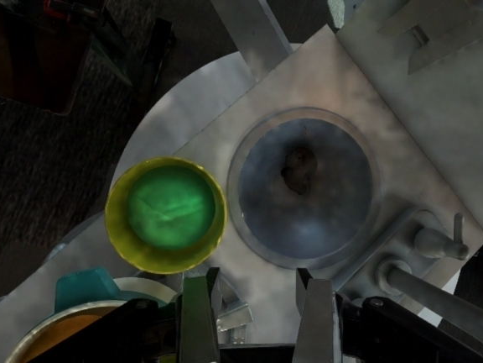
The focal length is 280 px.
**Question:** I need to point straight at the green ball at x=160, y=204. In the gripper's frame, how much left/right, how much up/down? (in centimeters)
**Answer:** Aligning the claw with the green ball at x=160, y=204 in the gripper's own frame takes 6.3 centimeters to the left and 4.4 centimeters up.

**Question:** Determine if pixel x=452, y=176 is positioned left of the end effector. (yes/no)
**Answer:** no

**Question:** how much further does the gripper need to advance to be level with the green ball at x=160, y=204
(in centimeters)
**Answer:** Along the gripper's pointing direction, the green ball at x=160, y=204 lies ahead of the fingertips by 1.7 centimeters.

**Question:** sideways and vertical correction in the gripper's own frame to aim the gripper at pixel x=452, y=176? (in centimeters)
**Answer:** The in-plane displacement from the gripper axis to pixel x=452, y=176 amounts to 20.7 centimeters to the right and 5.9 centimeters up.

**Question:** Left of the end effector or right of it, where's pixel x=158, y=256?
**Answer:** In the photo, pixel x=158, y=256 is found to the left of the gripper.

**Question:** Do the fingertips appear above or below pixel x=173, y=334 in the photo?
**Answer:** The fingertips appear above pixel x=173, y=334 in the photo.

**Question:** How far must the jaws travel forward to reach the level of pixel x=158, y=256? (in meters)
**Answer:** To be level with pixel x=158, y=256, the gripper must still advance 0.039 meters.

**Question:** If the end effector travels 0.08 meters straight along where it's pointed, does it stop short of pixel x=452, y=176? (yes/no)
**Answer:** yes

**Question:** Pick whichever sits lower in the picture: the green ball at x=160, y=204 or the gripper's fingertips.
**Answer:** In the picture, the gripper's fingertips appear lower than the green ball at x=160, y=204.

